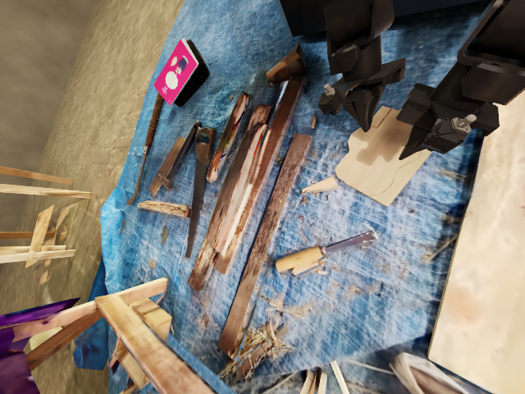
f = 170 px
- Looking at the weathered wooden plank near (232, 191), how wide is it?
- I'd say 7.6 cm.
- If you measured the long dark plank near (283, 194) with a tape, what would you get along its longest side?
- Approximately 60.7 cm.
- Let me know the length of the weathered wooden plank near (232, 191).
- Roughly 38.6 cm at its longest.
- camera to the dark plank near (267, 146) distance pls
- Close to 49.9 cm.
